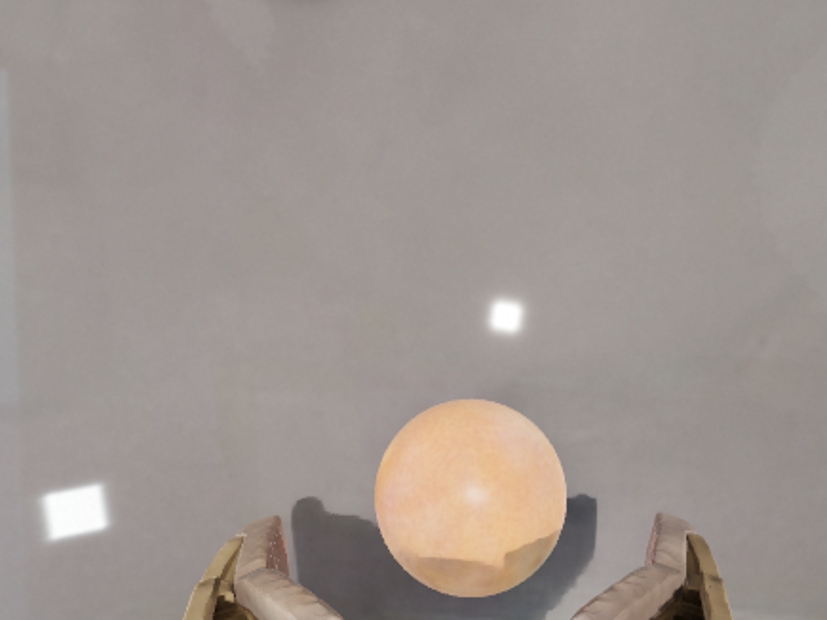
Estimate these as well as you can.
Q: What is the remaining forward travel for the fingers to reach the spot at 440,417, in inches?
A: Around 0.7 inches
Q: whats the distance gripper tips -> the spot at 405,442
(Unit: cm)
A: Around 4.1 centimetres
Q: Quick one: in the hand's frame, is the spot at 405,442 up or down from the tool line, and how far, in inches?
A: 1.1 inches up
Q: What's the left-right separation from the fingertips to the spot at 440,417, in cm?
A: 1.1 centimetres left
